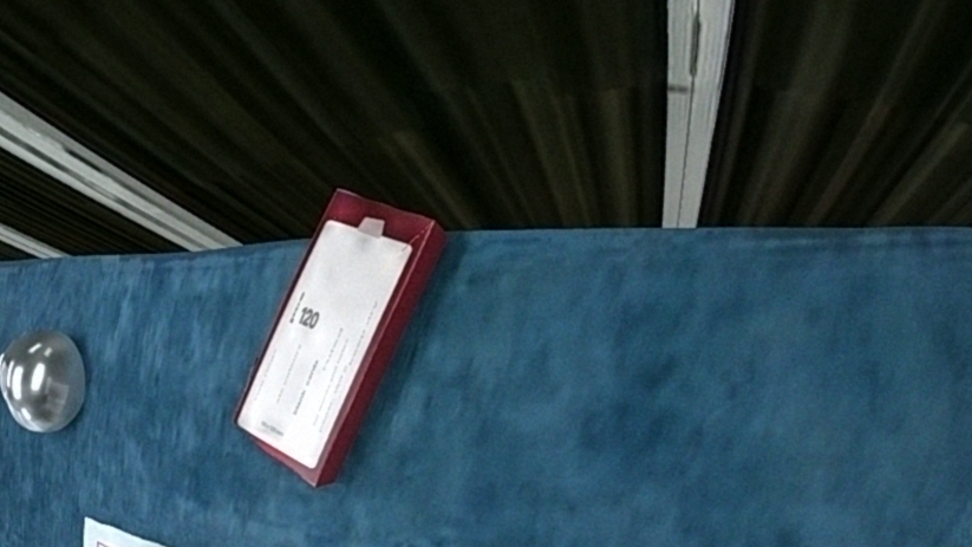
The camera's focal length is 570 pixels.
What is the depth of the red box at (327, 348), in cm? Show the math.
Real size ≈ 13.2 cm
Edge pixels: (277, 458), (393, 208)
Apparent size = √((393 - 277)² + (458 - 208)²) = 276 px
Depth = focal length × real size / apparent size = 570 × 13.2 / 276 = 27.3 cm
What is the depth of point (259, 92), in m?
0.312
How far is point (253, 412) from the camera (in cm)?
26.0
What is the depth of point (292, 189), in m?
0.421
